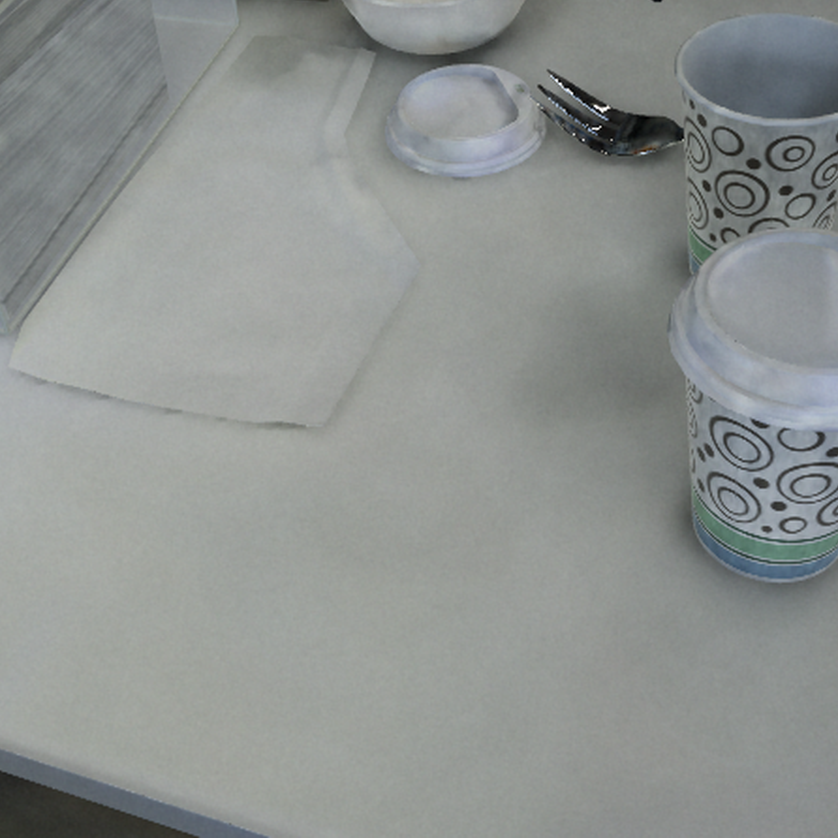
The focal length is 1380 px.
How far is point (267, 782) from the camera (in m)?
0.51
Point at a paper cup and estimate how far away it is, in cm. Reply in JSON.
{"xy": [788, 77], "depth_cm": 65.0}
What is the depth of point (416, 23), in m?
0.82
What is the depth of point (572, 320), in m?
0.67
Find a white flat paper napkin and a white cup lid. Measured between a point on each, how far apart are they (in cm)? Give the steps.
White flat paper napkin: at (243, 316), depth ≈ 69.8 cm
White cup lid: at (489, 126), depth ≈ 77.1 cm
Gap across the image ≈ 17.2 cm
Depth gap = 77.1 - 69.8 = 7.3 cm
Straight-line distance = √(gap across the image² + depth gap²) = √(17.2² + 7.3²) = 18.7 cm
